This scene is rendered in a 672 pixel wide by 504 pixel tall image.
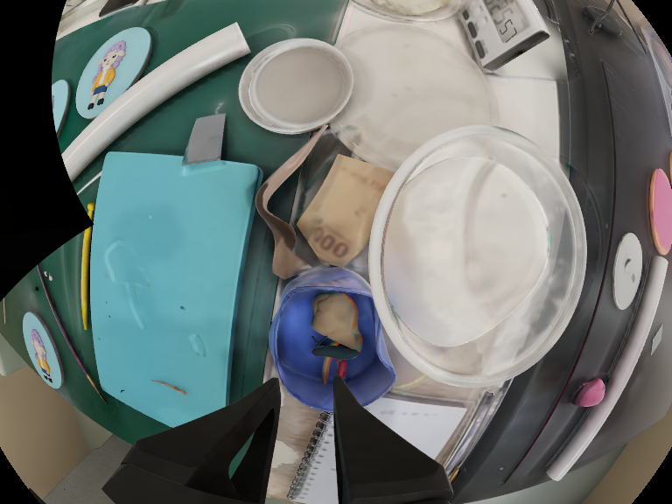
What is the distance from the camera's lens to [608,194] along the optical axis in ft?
0.436

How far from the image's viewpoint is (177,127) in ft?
0.486

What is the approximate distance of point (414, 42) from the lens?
0.475 ft

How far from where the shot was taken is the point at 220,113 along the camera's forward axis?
148 millimetres

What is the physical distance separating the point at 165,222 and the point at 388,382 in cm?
16.5

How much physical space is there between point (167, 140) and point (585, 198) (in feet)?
0.998

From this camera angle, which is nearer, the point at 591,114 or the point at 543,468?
the point at 591,114

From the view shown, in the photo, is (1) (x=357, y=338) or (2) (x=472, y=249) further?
(1) (x=357, y=338)

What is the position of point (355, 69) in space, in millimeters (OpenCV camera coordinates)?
(13, -119, 147)

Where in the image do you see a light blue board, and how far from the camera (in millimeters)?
[161, 233], 144 millimeters

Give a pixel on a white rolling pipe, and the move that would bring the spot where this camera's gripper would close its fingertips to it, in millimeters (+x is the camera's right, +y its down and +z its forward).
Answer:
(198, 67), offset (-75, -179, 16)

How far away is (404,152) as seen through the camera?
152 millimetres

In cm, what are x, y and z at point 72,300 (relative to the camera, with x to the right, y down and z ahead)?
(-24.3, 4.5, 15.8)

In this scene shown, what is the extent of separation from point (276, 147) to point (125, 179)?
11.1cm

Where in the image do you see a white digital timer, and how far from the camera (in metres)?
(513, 36), 0.103 metres

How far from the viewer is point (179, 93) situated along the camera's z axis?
0.146 m

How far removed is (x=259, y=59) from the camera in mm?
140

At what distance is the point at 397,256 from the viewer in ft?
0.439

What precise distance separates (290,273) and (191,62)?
150 mm
